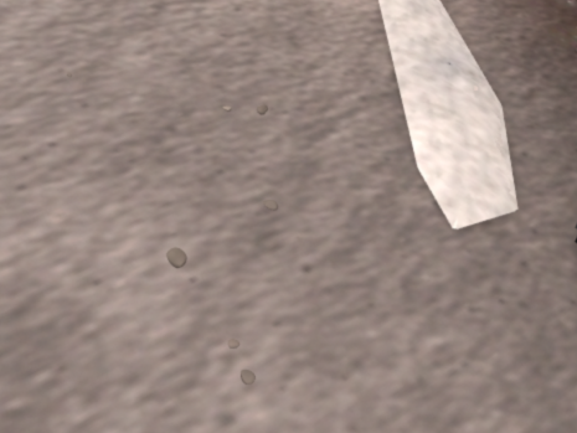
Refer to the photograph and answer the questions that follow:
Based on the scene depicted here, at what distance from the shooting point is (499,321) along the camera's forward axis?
86.5 centimetres

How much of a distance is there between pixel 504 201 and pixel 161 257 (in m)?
0.32

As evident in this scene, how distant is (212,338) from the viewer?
2.670 feet

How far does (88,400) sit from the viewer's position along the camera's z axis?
29.90 inches

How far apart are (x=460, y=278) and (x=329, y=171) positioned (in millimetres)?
163

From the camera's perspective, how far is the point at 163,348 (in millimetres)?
801

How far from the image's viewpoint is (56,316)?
809 mm

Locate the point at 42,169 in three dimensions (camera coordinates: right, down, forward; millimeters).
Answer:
(-212, -41, 921)

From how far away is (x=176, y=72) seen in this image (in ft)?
3.42

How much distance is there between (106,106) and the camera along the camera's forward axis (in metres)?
0.99

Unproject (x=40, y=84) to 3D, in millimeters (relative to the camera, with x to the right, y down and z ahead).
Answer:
(-233, -124, 1001)

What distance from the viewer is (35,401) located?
753mm

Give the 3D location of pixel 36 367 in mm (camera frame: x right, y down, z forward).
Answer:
(-183, 110, 774)

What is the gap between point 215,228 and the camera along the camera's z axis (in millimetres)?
897

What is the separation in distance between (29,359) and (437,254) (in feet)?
1.16
